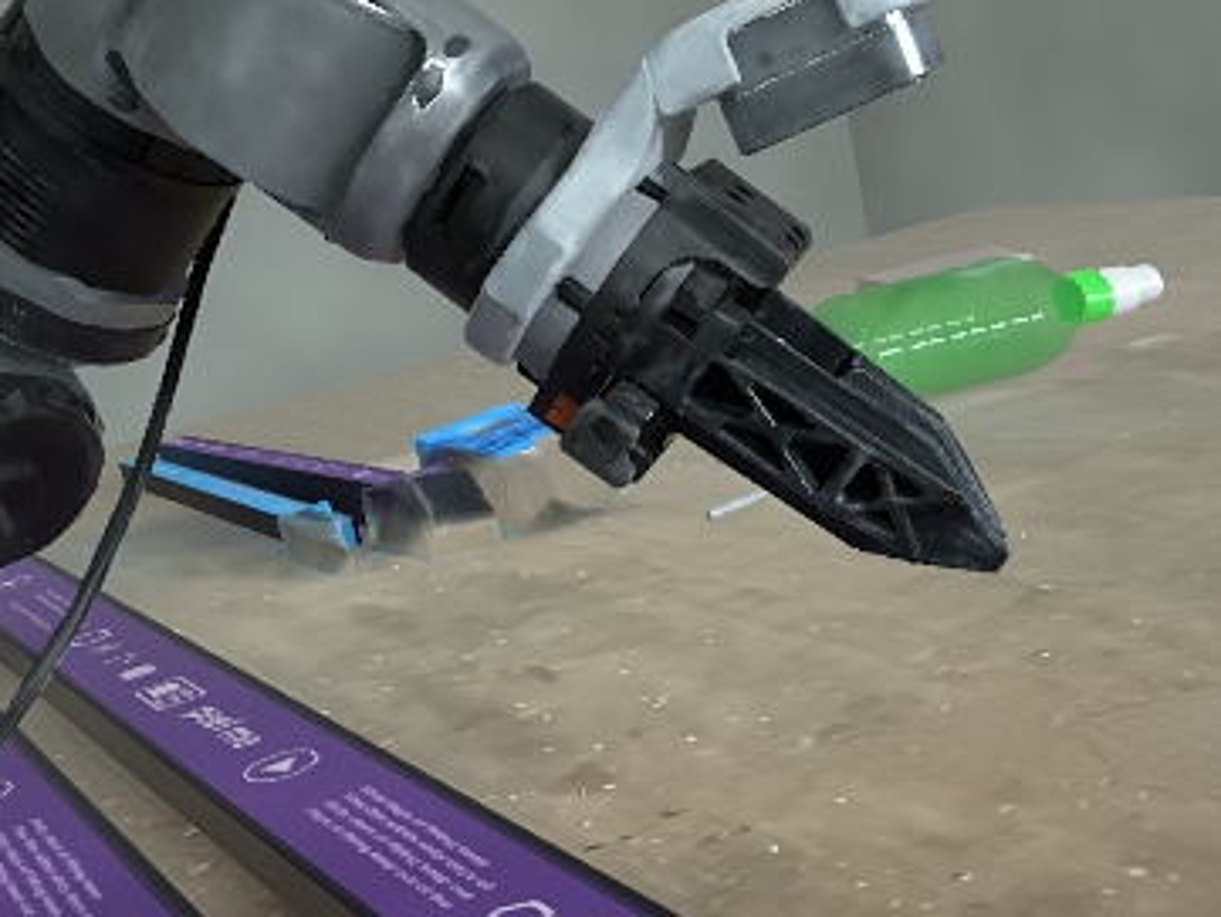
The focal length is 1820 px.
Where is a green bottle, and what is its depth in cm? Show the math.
Position in the image: (1033, 316)
Edge pixels: (977, 262), (1005, 378)
Span in pixels = √((1005 − 977)² + (378 − 262)²) = 119 px
Physical span ≈ 6.9 cm
Depth = focal length × physical span ÷ span in pixels = 1820 × 6.9 ÷ 119 = 105.5 cm
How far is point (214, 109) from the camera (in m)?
0.367
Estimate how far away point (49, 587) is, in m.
0.929
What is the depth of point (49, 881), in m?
0.541
